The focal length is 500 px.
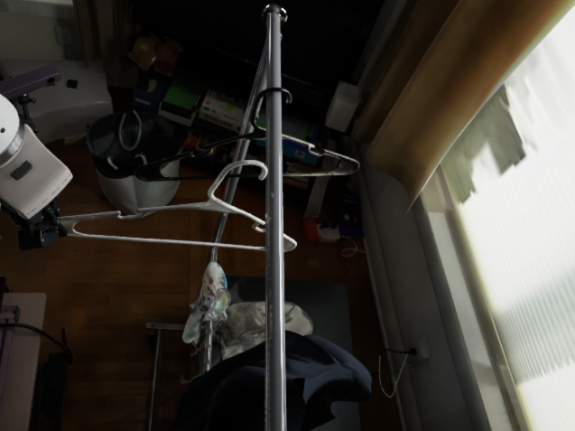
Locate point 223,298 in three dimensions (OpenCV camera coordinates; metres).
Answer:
(-0.183, 0.236, 1.425)

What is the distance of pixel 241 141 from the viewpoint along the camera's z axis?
1.05m

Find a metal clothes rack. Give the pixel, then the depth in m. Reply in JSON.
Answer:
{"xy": [272, 262], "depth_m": 0.602}

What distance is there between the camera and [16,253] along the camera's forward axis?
85.90 inches

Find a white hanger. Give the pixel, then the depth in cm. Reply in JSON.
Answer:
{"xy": [212, 205], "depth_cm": 68.3}

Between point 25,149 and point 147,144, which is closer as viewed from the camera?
point 25,149

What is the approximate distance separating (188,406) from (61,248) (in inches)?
51.49

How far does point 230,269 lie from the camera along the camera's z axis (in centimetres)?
239.2

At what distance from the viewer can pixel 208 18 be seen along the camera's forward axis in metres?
2.09

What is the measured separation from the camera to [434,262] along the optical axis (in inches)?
74.55

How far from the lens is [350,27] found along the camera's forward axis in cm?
193.7

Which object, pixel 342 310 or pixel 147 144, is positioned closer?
pixel 342 310

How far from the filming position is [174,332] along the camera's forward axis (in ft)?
7.13

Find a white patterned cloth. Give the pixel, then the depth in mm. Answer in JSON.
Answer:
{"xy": [219, 295], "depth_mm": 1375}

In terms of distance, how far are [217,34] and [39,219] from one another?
174.4 centimetres

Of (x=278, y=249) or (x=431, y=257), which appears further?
(x=431, y=257)

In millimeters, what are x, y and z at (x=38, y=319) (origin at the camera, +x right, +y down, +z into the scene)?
(-690, 288, 1375)

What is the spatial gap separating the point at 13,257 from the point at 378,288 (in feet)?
5.53

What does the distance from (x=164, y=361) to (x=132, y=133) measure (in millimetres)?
996

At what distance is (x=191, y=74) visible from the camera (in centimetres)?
223.9

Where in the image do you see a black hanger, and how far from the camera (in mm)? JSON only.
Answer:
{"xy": [143, 171], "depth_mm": 858}
